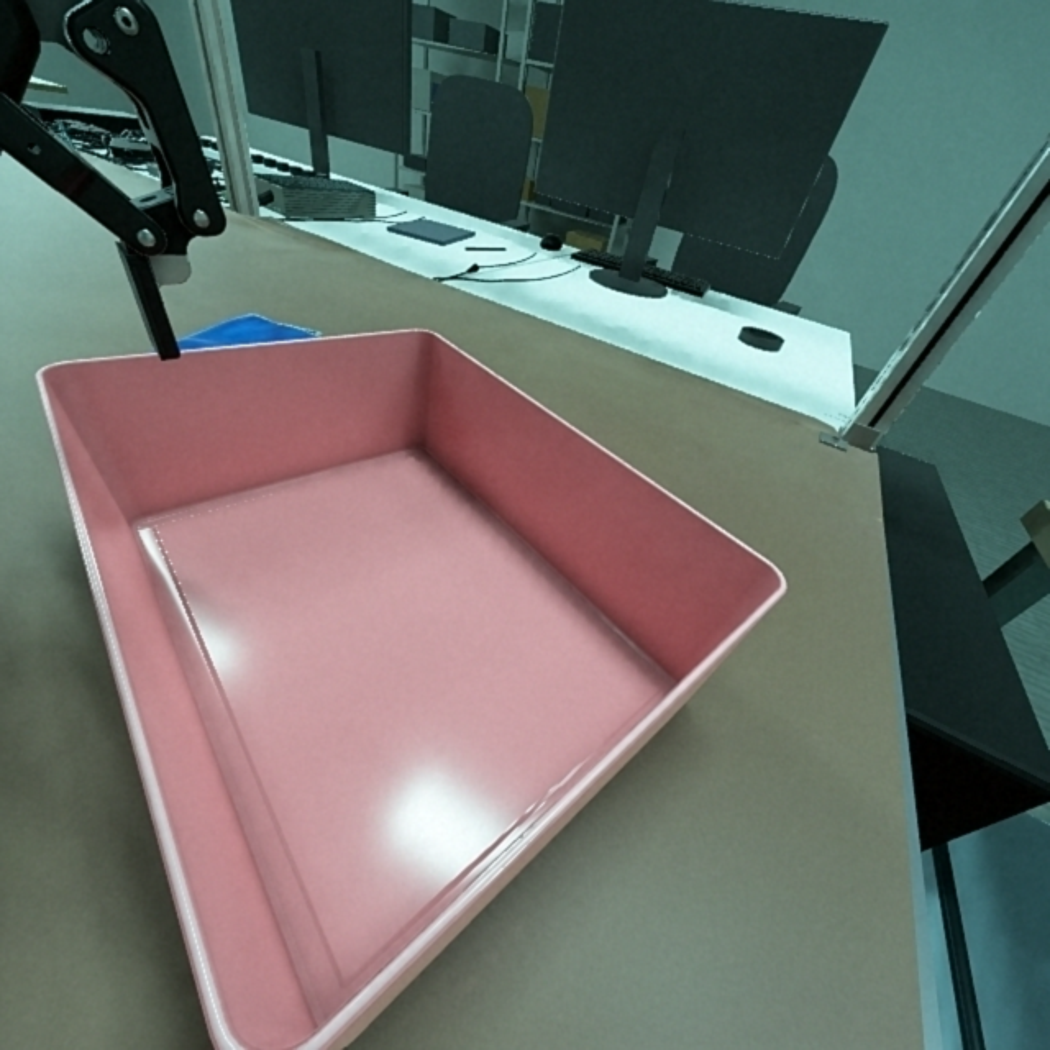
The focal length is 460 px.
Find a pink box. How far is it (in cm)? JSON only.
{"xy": [394, 742], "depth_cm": 22.9}
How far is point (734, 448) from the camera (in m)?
0.55
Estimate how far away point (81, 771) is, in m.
0.20
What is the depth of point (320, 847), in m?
0.19
